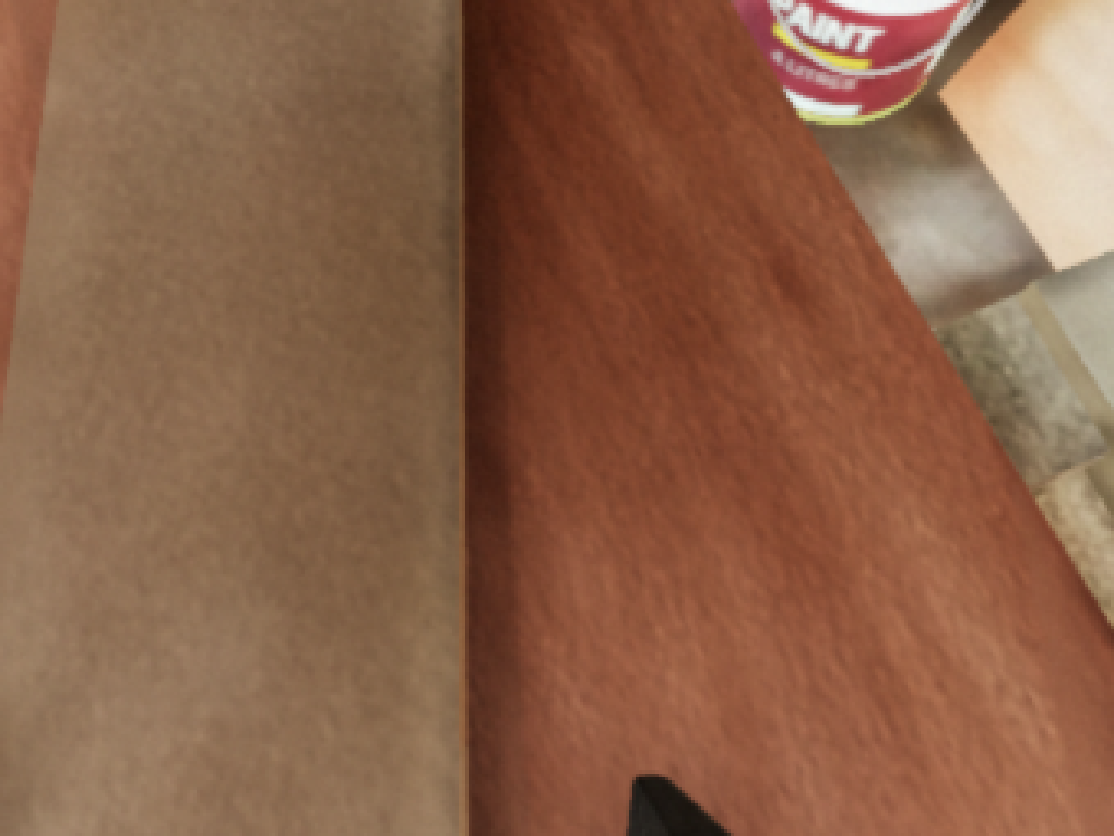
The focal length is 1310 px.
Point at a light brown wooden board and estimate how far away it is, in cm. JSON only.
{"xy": [224, 785], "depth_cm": 12.6}
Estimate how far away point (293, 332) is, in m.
0.144
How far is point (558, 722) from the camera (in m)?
0.144
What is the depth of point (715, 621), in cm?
14.8
